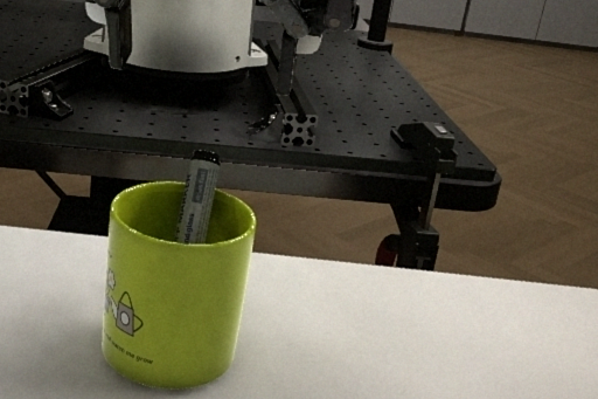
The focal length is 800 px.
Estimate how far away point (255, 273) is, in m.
0.600
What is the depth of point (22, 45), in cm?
95.5
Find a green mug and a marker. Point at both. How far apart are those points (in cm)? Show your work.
Green mug: pixel (174, 317), depth ≈ 44.1 cm
Marker: pixel (199, 222), depth ≈ 47.6 cm
Gap in the image plane ≈ 5.1 cm
Depth gap = 47.6 − 44.1 = 3.5 cm
Straight-line distance = √(gap in the image plane² + depth gap²) = √(5.1² + 3.5²) = 6.2 cm
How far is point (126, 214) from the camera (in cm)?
48.4
